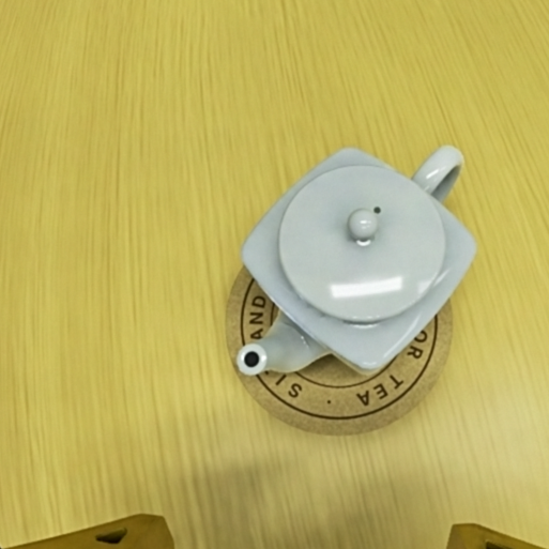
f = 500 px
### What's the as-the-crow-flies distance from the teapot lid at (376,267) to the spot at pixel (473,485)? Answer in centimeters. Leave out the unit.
11.6

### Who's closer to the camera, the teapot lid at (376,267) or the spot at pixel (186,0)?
teapot lid at (376,267)

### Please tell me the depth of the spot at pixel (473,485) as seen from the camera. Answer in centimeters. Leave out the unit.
18.8

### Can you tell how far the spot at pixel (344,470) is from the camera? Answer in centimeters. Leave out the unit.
19.9

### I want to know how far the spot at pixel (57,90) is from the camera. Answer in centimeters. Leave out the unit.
29.0

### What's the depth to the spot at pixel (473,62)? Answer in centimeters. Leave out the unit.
25.4

